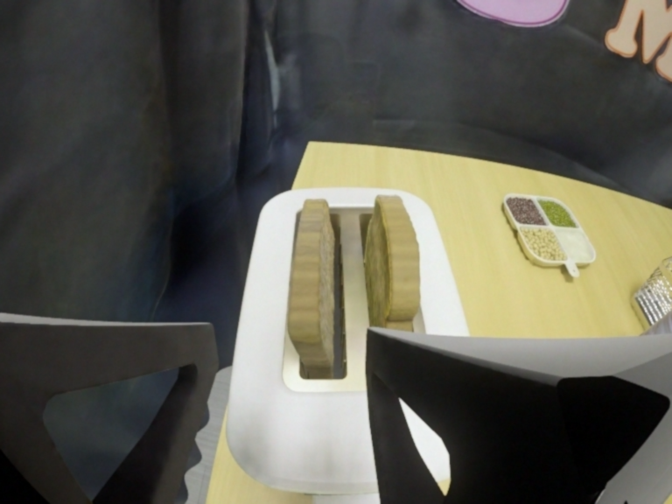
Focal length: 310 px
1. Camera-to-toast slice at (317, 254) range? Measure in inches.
6.4 inches
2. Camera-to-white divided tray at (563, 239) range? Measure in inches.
17.1 inches
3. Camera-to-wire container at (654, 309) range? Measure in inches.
13.4 inches
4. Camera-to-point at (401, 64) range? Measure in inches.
25.0 inches
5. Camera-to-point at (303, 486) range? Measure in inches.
4.5 inches
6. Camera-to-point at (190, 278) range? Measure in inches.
28.0 inches
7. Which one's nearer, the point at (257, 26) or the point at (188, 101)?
The point at (188, 101)
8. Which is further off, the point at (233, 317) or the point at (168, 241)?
The point at (233, 317)
